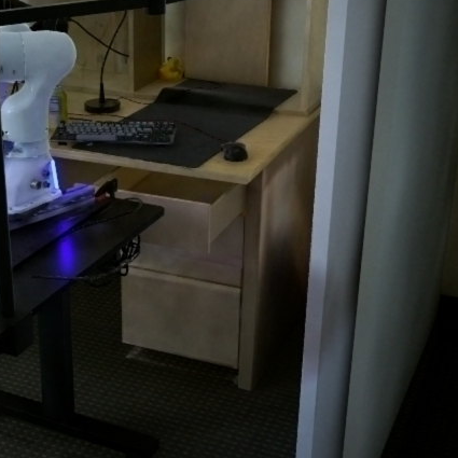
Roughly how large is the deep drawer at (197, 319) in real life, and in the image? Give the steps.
Actual size: about 39.3 cm
Opposite edges: (122, 305), (240, 327)
Size in pixels = sqrt((240 - 122)^2 + (327 - 305)^2) = 120 px
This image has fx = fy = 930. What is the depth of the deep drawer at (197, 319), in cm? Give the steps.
Distance from the camera = focal length * actual size / size in pixels = 930 * 39.3 / 120 = 304.6 cm
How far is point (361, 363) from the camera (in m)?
2.083
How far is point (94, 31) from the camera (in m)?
3.415
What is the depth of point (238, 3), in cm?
311.7
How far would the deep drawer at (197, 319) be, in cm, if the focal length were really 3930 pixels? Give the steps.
Distance from the camera = focal length * actual size / size in pixels = 3930 * 39.3 / 120 = 1287.1 cm
